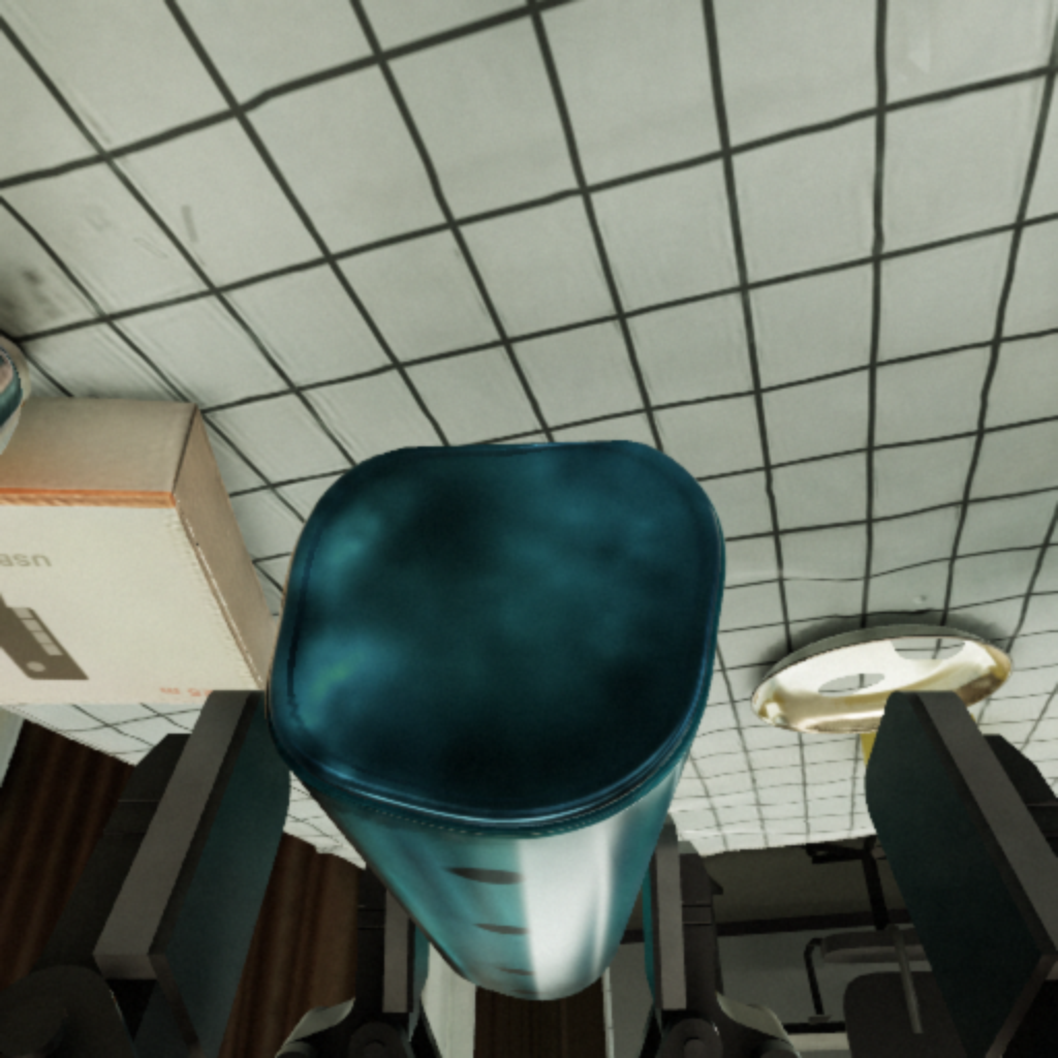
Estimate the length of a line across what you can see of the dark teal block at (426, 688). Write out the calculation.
True size: about 4.5 cm
Edge pixels: (271, 658), (692, 742)
Size in pixels = sqrt((692 - 271)^2 + (742 - 658)^2) = 429 px
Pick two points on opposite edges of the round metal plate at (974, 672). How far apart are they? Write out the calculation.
True size: about 13.5 cm
Edge pixels: (752, 708), (1001, 646)
Size in pixels = sqrt((1001 - 752)^2 + (708 - 646)^2) = 257 px
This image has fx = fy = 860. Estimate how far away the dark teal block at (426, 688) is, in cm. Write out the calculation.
Distance from the camera = focal length * true size / size in pixels = 860 * 4.5 / 429 = 9.0 cm
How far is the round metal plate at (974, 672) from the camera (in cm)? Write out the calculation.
Distance from the camera = focal length * true size / size in pixels = 860 * 13.5 / 257 = 45.2 cm
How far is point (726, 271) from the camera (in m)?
0.254
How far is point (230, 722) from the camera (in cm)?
10.3
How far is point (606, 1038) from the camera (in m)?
1.681
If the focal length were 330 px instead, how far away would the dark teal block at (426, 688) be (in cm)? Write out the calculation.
Distance from the camera = focal length * true size / size in pixels = 330 * 4.5 / 429 = 3.5 cm
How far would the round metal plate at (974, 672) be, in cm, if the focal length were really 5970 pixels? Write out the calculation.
Distance from the camera = focal length * true size / size in pixels = 5970 * 13.5 / 257 = 313.6 cm
